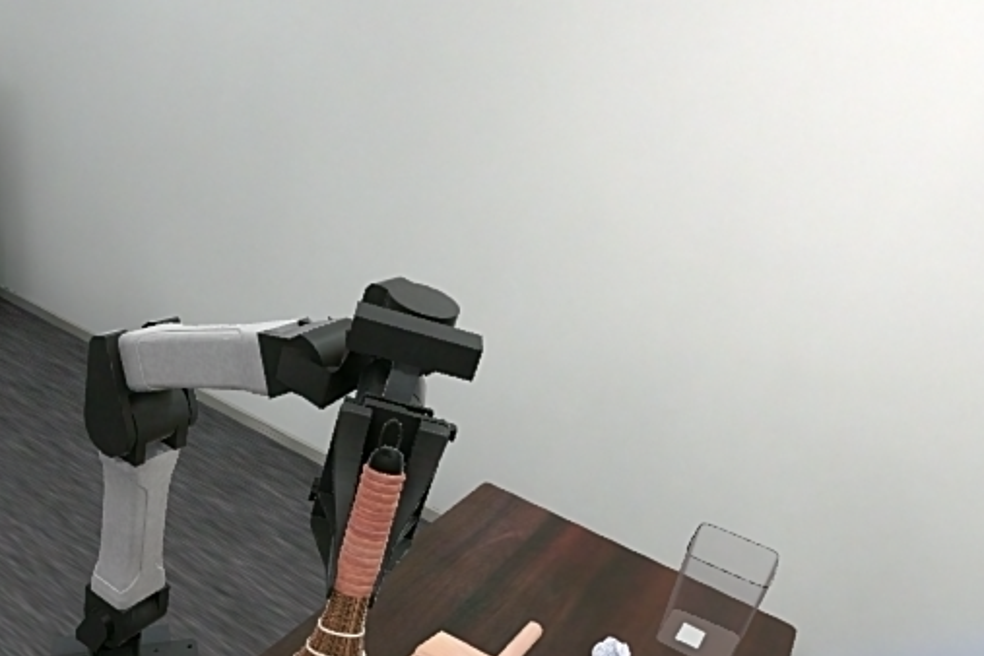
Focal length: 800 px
Determine the length of the clear plastic bin at [721, 602]. Answer: 19.8 cm.
